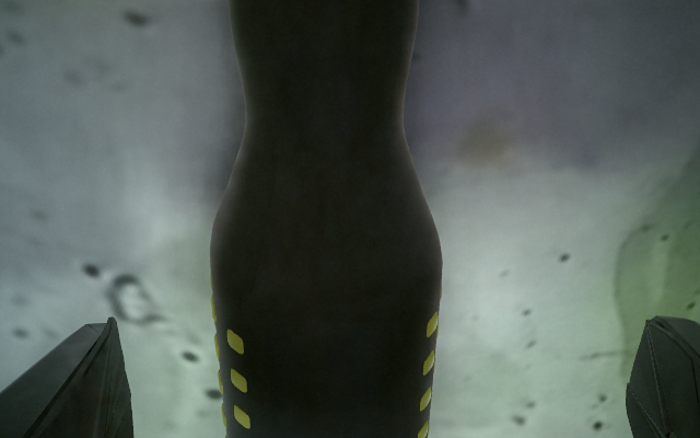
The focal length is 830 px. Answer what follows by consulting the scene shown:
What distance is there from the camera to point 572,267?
0.124 m

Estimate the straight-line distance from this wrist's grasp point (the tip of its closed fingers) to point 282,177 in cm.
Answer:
2.7

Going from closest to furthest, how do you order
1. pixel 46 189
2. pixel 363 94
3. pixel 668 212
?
pixel 363 94, pixel 46 189, pixel 668 212

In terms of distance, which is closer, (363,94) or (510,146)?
(363,94)

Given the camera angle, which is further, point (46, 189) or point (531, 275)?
point (531, 275)

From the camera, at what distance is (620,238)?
0.123m

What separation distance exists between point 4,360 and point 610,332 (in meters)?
0.091

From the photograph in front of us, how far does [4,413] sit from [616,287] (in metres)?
0.091

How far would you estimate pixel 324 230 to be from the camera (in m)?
0.082

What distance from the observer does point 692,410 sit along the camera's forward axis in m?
0.079

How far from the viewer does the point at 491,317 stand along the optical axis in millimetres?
126

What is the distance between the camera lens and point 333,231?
8.3 centimetres

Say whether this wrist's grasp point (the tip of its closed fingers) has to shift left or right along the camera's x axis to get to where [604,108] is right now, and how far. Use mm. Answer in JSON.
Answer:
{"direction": "right", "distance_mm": 30}

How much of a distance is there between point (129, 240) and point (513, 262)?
5.4cm

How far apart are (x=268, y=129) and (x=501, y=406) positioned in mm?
77

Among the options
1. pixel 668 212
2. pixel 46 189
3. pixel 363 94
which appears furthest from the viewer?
pixel 668 212

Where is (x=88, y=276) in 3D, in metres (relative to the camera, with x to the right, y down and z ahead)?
(-0.034, 0.007, 0.108)

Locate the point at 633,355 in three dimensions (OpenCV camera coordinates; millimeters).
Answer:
(47, 23, 137)

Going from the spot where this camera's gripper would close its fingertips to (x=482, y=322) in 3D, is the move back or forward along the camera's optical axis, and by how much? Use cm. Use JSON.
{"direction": "forward", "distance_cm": 3.1}

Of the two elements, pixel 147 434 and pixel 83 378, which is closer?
pixel 83 378

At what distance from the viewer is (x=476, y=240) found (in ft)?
0.386

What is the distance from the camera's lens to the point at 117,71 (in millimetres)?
94

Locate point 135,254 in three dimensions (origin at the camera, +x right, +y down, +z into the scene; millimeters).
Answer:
(-28, 5, 108)

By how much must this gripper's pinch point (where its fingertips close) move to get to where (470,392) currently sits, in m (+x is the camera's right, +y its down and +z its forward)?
(0.016, 0.011, 0.038)

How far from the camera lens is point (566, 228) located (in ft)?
0.393
